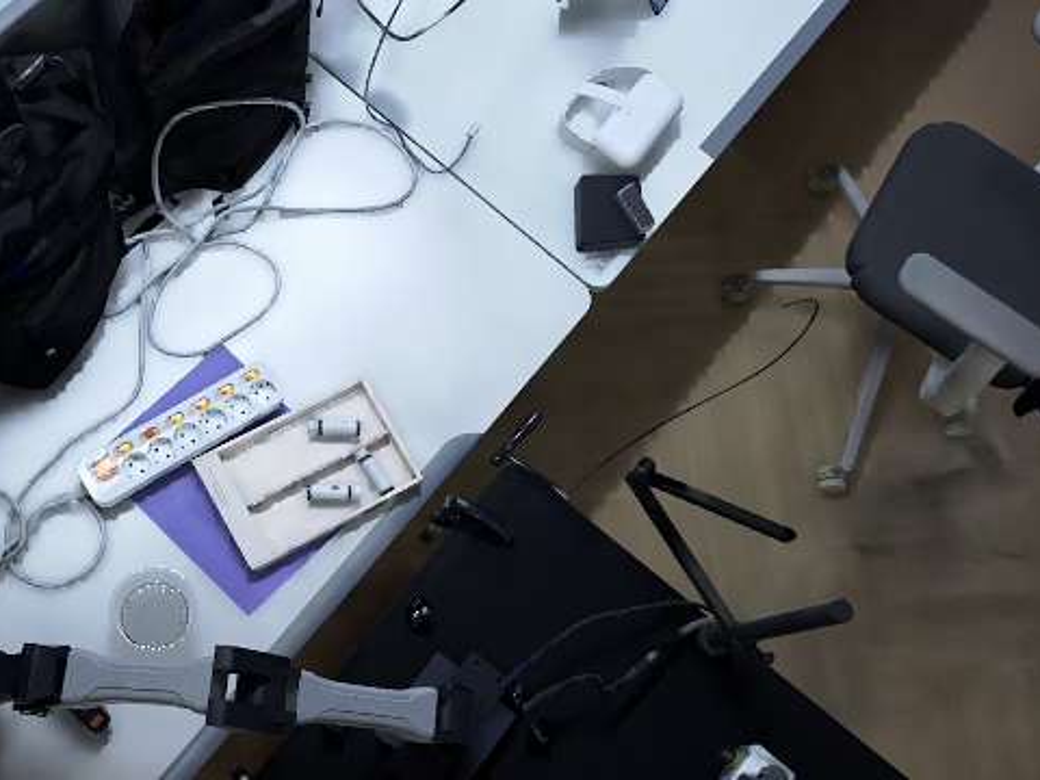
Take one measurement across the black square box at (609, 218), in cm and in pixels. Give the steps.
Physical span ≈ 13.1 cm
Opposite edges: (609, 173), (609, 250)
Span in pixels = 250 - 173 = 77 px
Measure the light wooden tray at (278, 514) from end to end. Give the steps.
Physical span ≈ 28.2 cm
Opposite edges: (223, 516), (391, 427)
Span in pixels = sqrt((391 - 223)^2 + (516 - 427)^2) = 190 px
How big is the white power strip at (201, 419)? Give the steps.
Physical span ≈ 34.1 cm
Opposite edges: (67, 499), (274, 377)
Span in pixels = sqrt((274 - 67)^2 + (499 - 377)^2) = 240 px
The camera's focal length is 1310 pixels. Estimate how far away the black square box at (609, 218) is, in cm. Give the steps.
Distance = focal length * physical span / span in pixels = 1310 * 13.1 / 77 = 222.9 cm
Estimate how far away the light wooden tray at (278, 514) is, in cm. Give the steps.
Distance = focal length * physical span / span in pixels = 1310 * 28.2 / 190 = 194.4 cm
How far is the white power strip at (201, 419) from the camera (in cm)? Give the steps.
Distance = focal length * physical span / span in pixels = 1310 * 34.1 / 240 = 186.1 cm
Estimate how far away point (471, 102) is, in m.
2.194
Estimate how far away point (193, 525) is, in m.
1.892
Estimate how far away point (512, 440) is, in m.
2.046
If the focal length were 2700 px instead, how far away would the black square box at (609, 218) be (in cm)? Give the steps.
Distance = focal length * physical span / span in pixels = 2700 * 13.1 / 77 = 459.4 cm
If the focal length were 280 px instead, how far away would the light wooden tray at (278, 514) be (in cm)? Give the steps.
Distance = focal length * physical span / span in pixels = 280 * 28.2 / 190 = 41.6 cm
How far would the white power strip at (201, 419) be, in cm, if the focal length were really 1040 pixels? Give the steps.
Distance = focal length * physical span / span in pixels = 1040 * 34.1 / 240 = 147.8 cm
